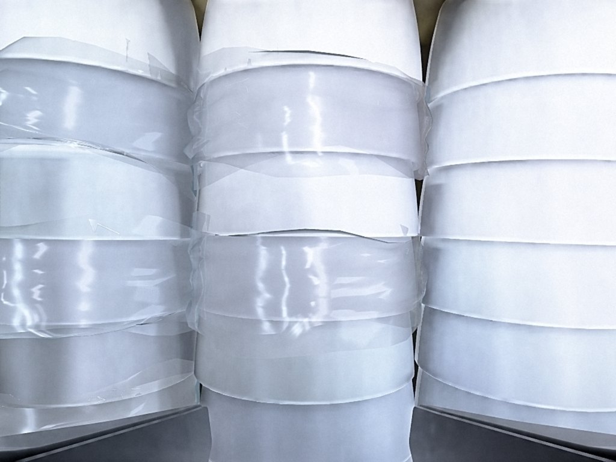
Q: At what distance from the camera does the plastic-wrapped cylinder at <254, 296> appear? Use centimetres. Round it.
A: 19 centimetres
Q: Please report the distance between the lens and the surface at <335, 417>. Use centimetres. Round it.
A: 20 centimetres
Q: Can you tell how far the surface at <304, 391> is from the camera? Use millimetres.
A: 195 millimetres
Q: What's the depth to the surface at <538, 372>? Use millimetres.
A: 201 millimetres
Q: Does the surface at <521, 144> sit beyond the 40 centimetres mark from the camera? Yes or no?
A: No
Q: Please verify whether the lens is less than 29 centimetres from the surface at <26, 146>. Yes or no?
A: Yes
